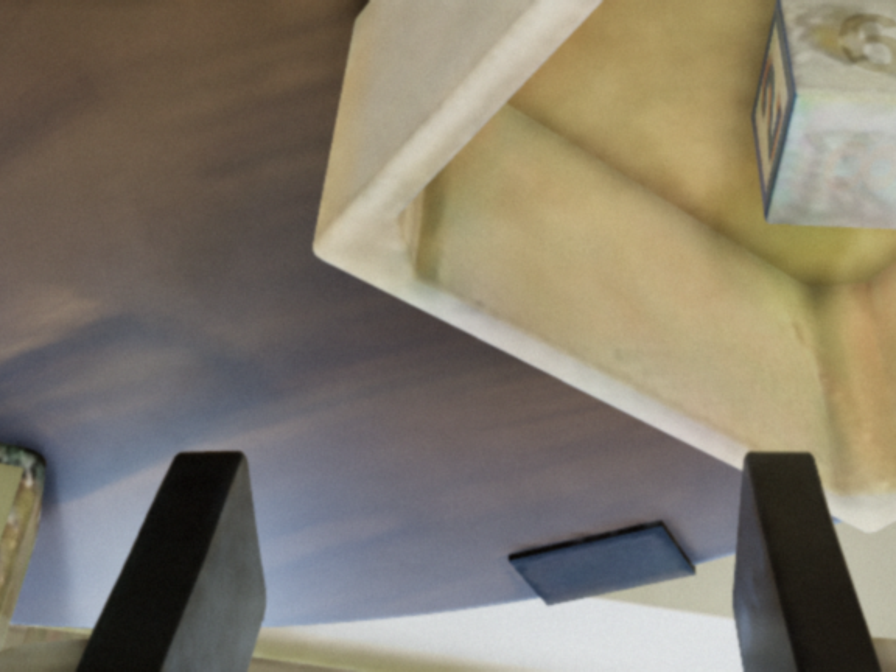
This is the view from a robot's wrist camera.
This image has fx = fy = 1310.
> With 0.055 m more along my pointing direction, would I still be short of the alphabet block? True or false?
True.
> Which is closest to the pincers, pixel (291, 619) or pixel (493, 490)?
Pixel (493, 490).
> Which horizontal and vertical shift centers the end effector on the alphabet block? A rough figure will do.
0.05 m to the right; 0.00 m up.
> How much farther forward along the tool axis is pixel (28, 31) than the fingertips? A rough figure will do.
0.13 m.
> sideways and vertical correction to aim the gripper at pixel (28, 31)? A rough figure will do.
0.09 m to the left; 0.01 m up.
